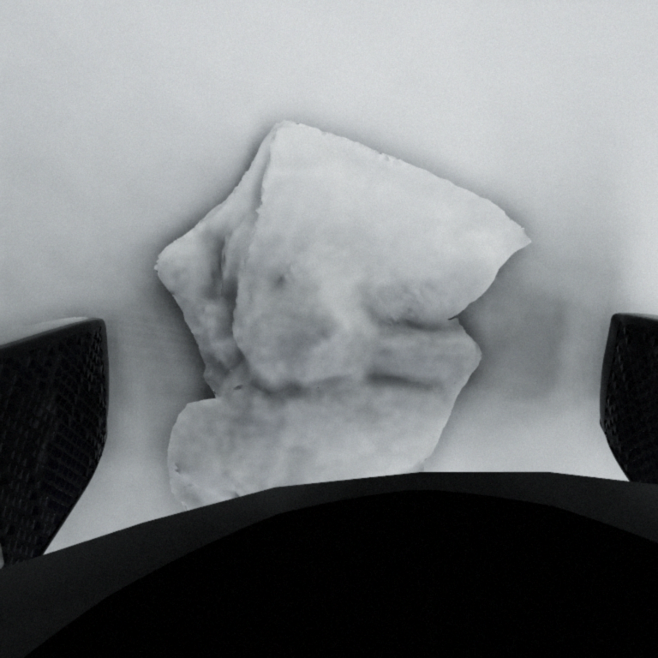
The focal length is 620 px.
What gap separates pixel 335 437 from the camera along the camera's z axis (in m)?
0.104

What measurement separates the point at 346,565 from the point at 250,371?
0.083 m

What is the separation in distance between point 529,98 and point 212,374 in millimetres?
71

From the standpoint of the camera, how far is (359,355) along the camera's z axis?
0.329 feet

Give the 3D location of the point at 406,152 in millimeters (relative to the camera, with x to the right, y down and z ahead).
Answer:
(13, -30, 105)

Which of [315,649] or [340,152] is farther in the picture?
[340,152]

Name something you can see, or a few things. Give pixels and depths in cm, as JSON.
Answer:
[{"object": "crumpled white tissue", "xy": [301, 294], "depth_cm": 9.2}]

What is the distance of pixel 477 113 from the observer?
103 mm

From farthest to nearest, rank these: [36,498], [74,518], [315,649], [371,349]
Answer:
[74,518], [371,349], [36,498], [315,649]

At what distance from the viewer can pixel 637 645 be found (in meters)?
0.018

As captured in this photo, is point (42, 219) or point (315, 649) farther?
point (42, 219)

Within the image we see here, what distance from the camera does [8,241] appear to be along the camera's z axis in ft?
0.360

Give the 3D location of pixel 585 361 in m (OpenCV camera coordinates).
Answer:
(0.048, 0.006, 0.115)

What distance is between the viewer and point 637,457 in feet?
0.314

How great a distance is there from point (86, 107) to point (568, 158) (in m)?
0.082

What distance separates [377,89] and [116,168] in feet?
0.152

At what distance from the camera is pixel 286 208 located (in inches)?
3.51

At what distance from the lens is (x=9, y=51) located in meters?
0.101
